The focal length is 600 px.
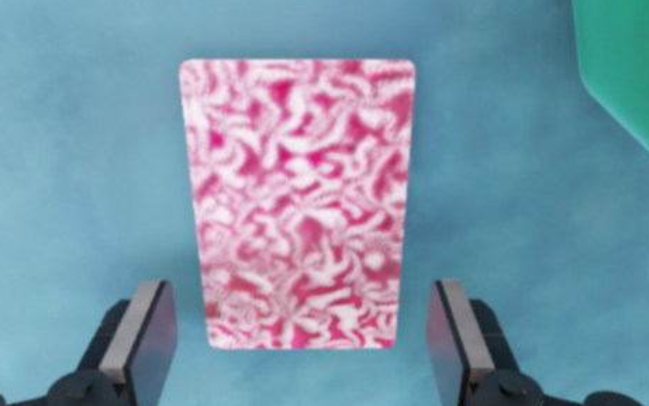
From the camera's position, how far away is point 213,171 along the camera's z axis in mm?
155

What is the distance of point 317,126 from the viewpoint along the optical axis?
0.151 metres

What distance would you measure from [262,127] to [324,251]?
0.126ft

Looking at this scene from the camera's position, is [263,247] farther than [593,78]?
Yes

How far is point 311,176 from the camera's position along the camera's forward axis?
156 millimetres

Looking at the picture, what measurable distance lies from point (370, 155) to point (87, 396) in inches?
3.37

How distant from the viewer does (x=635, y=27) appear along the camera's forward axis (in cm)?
10.4

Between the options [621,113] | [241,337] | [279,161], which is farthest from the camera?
[241,337]

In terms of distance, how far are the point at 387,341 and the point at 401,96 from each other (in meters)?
0.074

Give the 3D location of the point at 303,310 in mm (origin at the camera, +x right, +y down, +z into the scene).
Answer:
(-6, 31, 174)

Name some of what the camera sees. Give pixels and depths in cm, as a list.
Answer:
- card (337, 158): 15.4 cm

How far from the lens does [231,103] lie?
148 mm

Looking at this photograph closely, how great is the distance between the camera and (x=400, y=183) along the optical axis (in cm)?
15.7

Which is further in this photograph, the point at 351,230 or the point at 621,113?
the point at 351,230

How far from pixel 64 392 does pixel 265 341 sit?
0.072m

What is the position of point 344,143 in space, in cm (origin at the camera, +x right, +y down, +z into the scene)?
(0.5, -1.5, 15.3)

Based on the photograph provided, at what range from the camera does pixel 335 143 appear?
0.152 meters

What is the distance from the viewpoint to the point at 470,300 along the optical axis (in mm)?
153
